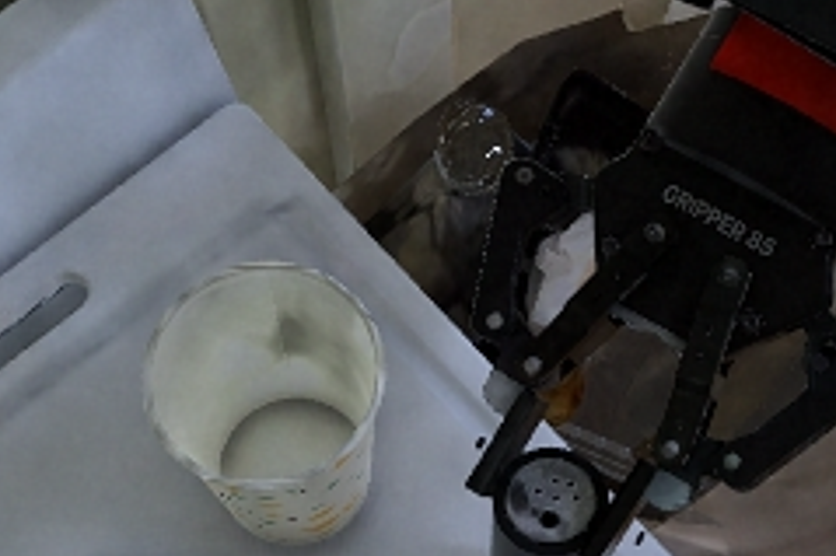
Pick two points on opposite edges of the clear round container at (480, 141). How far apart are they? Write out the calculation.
Physical size ≈ 5.0 cm
Edge pixels: (475, 101), (475, 195)
Size in the image = 195 - 101 = 94 px
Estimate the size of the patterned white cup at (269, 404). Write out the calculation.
Physical size ≈ 8.4 cm
Edge pixels: (199, 475), (367, 307)
Size in the image = √((367 - 199)² + (475 - 307)²) = 238 px
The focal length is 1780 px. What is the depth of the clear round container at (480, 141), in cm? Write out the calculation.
Distance = focal length × physical size / size in the image = 1780 × 5.0 / 94 = 94.7 cm
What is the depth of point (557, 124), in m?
0.93
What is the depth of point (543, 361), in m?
0.57
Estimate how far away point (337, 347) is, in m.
0.68
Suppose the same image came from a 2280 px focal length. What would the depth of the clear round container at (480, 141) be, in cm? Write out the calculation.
Distance = focal length × physical size / size in the image = 2280 × 5.0 / 94 = 121.3 cm
